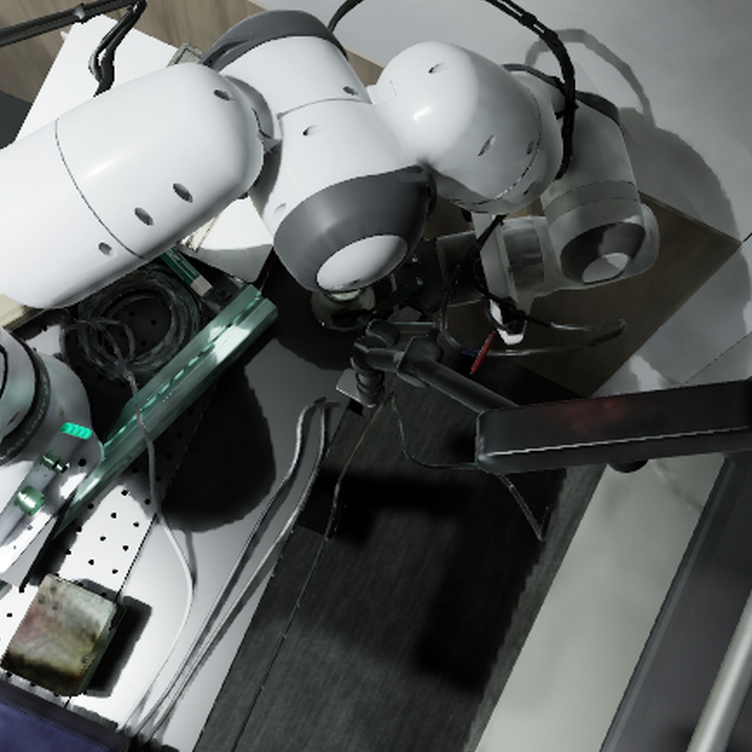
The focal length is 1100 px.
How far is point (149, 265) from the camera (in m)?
1.190
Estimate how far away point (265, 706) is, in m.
2.044
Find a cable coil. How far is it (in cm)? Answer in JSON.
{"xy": [146, 278], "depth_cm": 117.9}
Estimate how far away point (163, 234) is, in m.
0.722
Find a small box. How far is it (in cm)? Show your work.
Position in the image: (71, 629)
Endpoints: (22, 617), (101, 656)
Span in the image = sqrt((101 - 22)**2 + (656 - 617)**2) = 88 px
Real span ~ 8.8 cm
Depth = focal length * real span / span in the image = 1100 * 8.8 / 88 = 110.0 cm
